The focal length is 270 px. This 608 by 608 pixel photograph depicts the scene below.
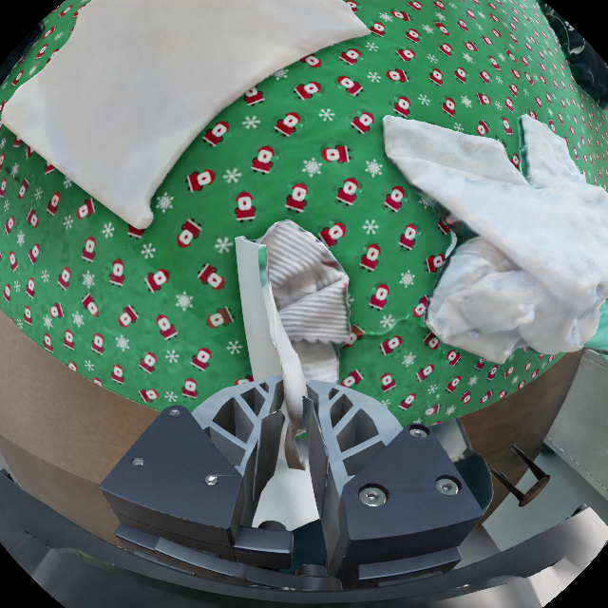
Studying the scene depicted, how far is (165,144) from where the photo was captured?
15.2cm

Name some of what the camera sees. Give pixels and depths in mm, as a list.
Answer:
- crumpled white shirt [556, 266]: 132 mm
- flat white garment [184, 64]: 133 mm
- beige ribbed garment [307, 283]: 193 mm

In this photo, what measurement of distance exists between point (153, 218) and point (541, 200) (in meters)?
0.336

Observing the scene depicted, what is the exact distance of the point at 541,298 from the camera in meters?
0.151

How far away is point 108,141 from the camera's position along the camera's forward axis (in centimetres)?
14.1

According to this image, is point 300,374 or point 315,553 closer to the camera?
point 300,374

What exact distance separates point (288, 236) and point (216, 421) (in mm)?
140

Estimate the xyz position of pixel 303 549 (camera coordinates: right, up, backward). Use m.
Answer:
(0.000, -0.208, -0.157)

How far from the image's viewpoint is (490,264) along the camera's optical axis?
0.555 feet

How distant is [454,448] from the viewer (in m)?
0.279

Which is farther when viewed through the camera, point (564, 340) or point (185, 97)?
point (564, 340)

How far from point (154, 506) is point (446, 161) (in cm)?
25.6

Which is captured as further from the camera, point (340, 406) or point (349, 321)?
point (349, 321)

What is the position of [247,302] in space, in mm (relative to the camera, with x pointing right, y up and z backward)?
(-37, 1, -173)

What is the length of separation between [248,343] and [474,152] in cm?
25.0

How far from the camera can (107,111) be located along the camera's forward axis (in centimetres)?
13.3

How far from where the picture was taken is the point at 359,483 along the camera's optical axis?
0.041 metres

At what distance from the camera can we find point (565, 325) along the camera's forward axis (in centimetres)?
16.3
